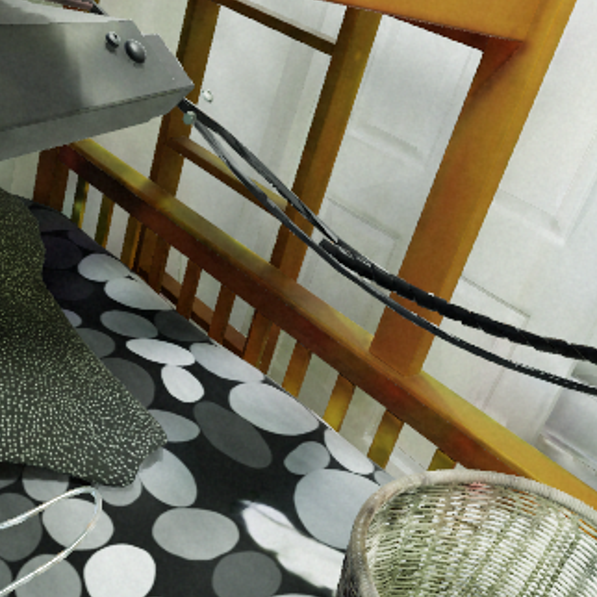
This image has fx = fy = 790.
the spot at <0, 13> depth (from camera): 0.25 metres
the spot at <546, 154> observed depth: 1.83 metres
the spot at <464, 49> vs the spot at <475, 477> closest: The spot at <475, 477>
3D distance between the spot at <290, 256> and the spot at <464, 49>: 0.86 metres
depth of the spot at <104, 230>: 1.67 metres
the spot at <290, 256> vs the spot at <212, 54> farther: The spot at <212, 54>
